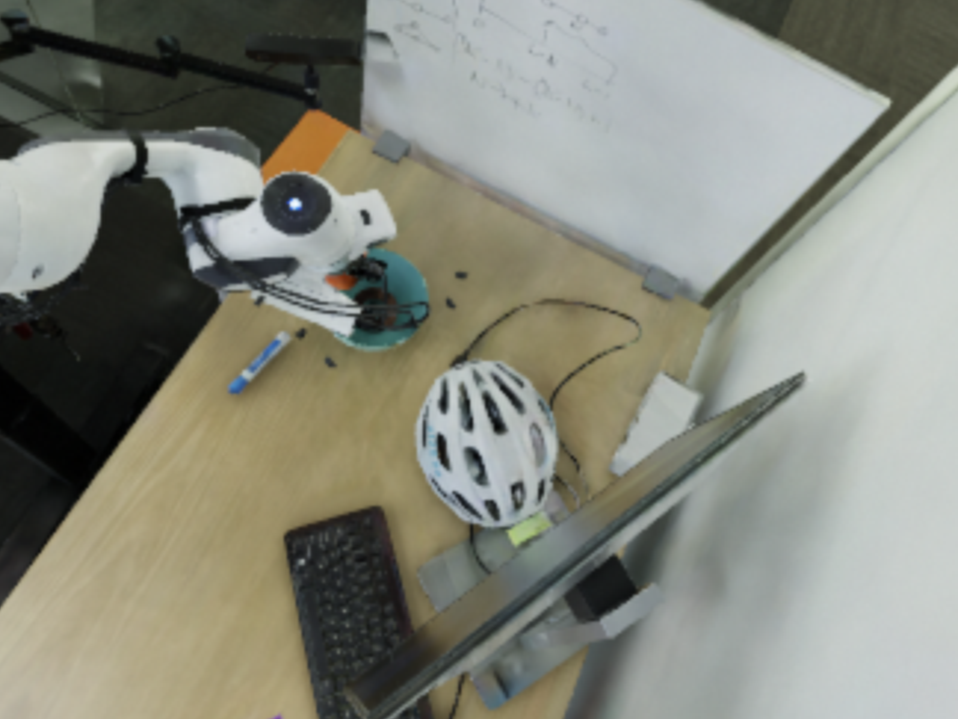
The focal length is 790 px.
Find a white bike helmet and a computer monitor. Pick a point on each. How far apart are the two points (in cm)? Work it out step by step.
White bike helmet: at (504, 442), depth ~ 111.6 cm
Computer monitor: at (504, 611), depth ~ 65.2 cm
Gap in the image plane ~ 6.9 cm
Depth gap = 111.6 - 65.2 = 46.4 cm
Distance = sqrt(gap in the image plane**2 + depth gap**2) = sqrt(6.9**2 + 46.4**2) = 46.9 cm
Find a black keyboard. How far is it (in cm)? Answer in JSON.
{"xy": [332, 563], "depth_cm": 109.5}
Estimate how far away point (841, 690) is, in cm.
65.7
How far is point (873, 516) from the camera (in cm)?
73.9
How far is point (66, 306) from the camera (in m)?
1.928
